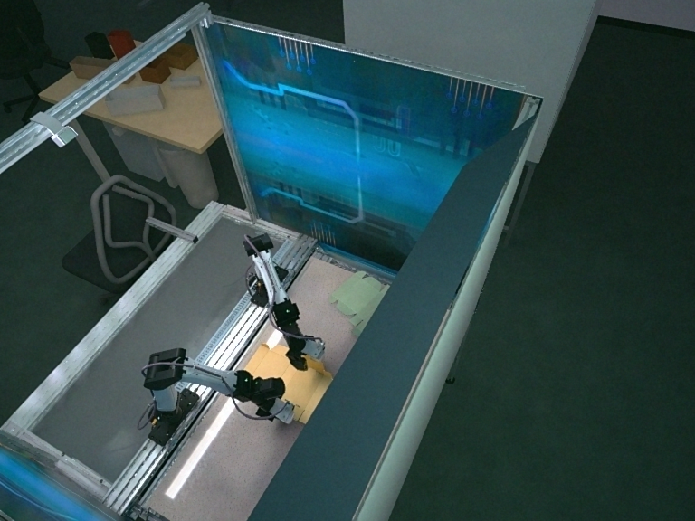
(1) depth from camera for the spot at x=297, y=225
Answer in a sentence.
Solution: From the viewpoint of this photo, the spot at x=297, y=225 is 2.14 metres away.
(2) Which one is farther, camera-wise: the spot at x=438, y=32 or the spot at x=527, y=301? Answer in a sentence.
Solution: Of the spot at x=438, y=32 and the spot at x=527, y=301, the more remote from the camera is the spot at x=527, y=301.
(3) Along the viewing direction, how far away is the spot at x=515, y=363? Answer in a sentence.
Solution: The distance from the camera to the spot at x=515, y=363 is 2.55 metres.
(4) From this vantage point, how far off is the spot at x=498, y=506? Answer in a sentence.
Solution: The camera is separated from the spot at x=498, y=506 by 2.14 metres.
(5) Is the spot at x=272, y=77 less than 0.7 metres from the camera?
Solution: No.
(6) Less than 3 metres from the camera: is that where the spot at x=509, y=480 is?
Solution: Yes.
